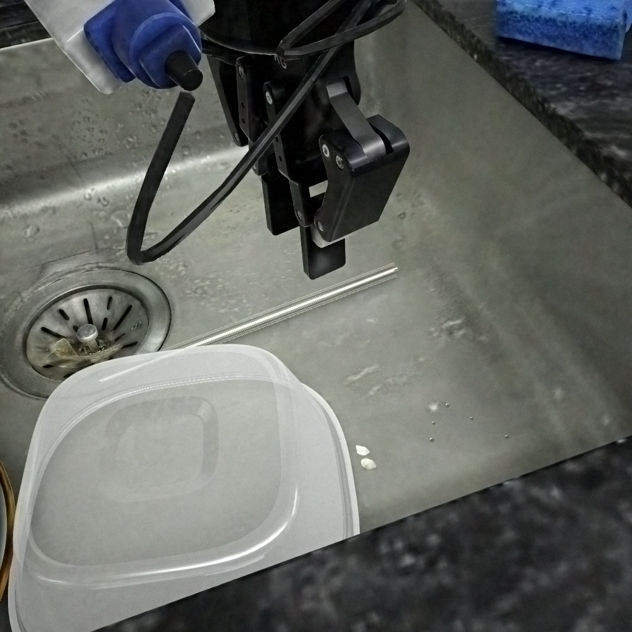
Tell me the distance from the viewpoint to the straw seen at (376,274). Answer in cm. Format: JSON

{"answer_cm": 46.7}

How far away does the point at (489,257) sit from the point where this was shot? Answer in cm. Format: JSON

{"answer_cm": 45.0}

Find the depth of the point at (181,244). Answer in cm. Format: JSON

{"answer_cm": 51.7}

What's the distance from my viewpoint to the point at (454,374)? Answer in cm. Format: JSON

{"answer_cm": 42.0}

